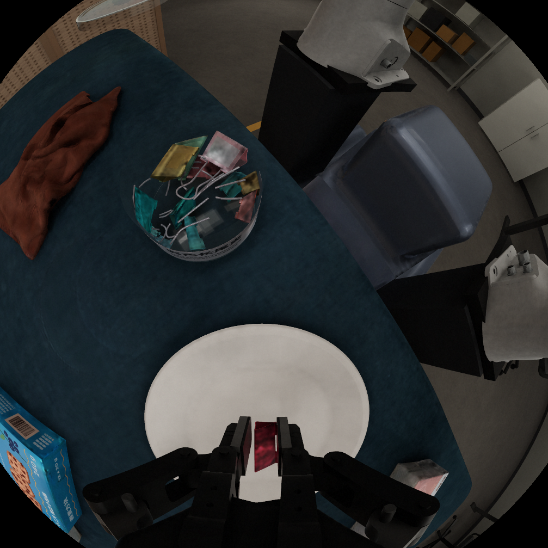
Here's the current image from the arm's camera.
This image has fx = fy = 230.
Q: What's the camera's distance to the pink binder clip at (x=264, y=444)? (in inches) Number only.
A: 4.6
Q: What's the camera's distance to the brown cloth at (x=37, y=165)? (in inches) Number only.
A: 5.5
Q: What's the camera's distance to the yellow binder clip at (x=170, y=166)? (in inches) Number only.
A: 5.7
